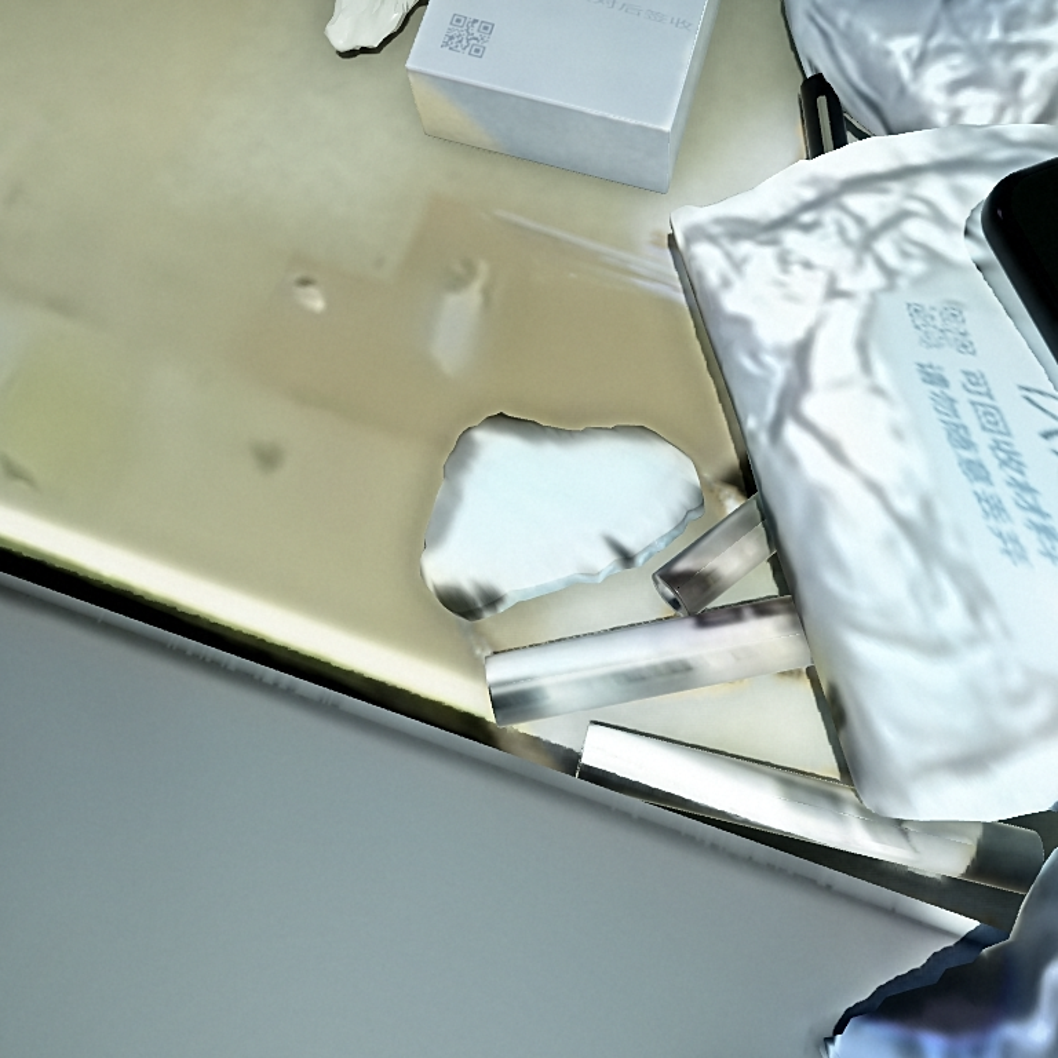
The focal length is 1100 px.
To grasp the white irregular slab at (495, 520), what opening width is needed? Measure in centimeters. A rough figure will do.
4 centimeters.
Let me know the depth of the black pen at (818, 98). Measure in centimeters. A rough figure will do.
29 centimeters.
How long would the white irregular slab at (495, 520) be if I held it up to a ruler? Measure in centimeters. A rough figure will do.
7 centimeters.
